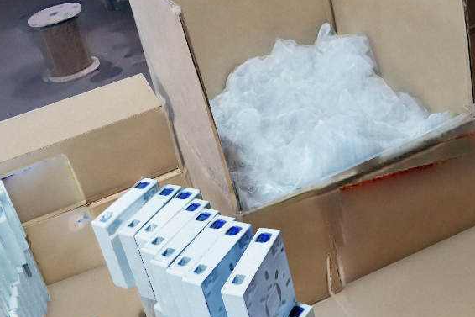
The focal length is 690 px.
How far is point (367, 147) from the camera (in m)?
0.73
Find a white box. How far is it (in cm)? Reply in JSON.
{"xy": [264, 306], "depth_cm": 59.2}
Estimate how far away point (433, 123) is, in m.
0.75
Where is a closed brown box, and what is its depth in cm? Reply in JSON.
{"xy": [53, 169], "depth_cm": 85.6}
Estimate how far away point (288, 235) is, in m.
0.72
